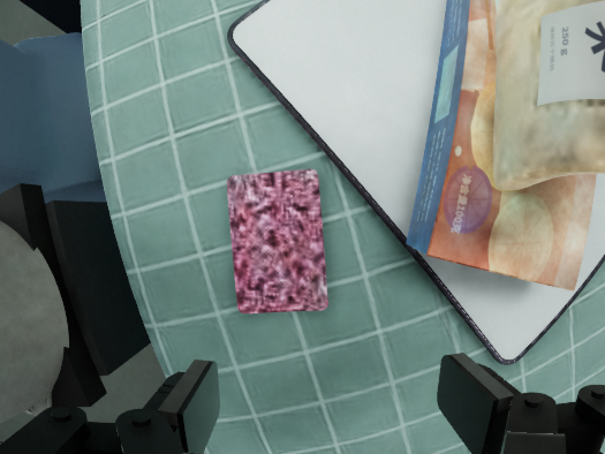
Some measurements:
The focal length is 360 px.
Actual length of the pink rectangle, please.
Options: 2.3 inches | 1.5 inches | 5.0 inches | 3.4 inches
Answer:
3.4 inches
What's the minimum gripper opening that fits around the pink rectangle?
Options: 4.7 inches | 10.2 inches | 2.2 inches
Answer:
2.2 inches
